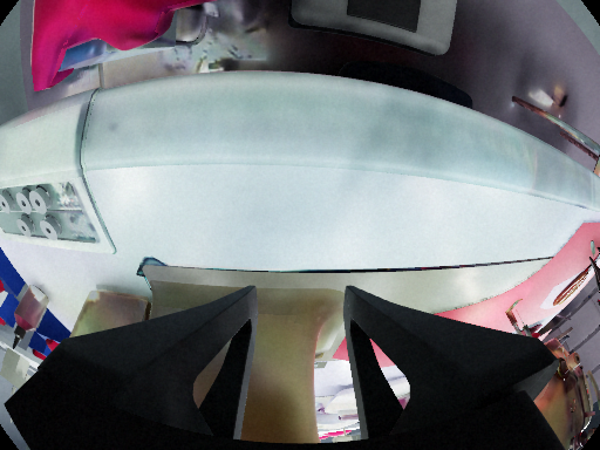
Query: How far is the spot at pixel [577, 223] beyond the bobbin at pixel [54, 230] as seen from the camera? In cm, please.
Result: 5
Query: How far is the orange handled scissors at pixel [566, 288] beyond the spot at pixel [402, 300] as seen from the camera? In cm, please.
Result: 7
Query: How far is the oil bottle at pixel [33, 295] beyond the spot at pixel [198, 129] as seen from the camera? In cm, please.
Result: 6
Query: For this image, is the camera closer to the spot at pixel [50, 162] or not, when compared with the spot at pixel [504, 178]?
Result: yes
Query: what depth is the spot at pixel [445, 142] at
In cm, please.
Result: 13
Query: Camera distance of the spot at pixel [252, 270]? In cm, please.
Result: 17
